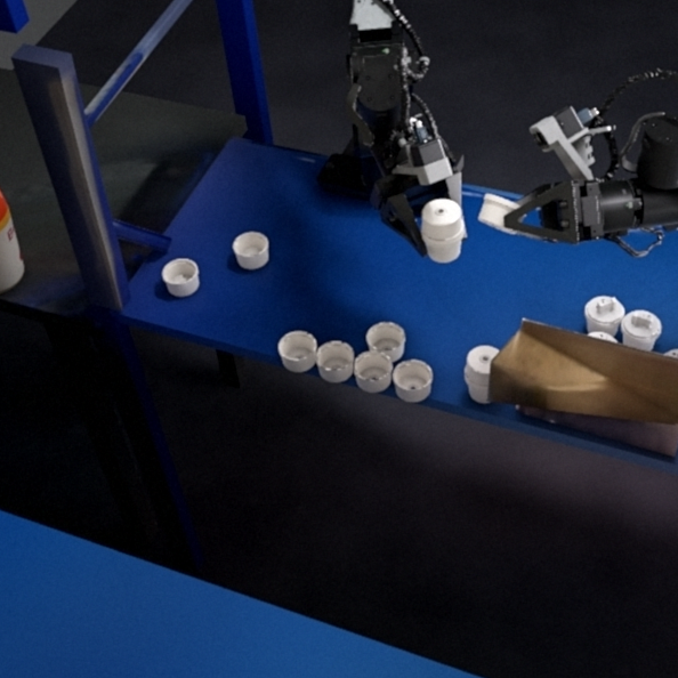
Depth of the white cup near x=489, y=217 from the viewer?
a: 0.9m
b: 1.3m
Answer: b
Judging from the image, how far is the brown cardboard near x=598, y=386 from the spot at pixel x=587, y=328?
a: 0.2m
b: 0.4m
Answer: a
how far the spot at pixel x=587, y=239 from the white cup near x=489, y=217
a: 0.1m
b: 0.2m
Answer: a
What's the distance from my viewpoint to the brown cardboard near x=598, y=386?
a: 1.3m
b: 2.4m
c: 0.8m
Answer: a
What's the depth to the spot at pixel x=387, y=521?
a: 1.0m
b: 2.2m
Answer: b
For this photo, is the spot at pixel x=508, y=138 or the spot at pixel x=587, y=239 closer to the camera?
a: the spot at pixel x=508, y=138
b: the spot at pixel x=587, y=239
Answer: b
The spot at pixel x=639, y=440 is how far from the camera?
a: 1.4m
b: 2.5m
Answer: a
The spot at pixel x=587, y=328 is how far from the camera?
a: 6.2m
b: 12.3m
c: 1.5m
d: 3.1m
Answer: c
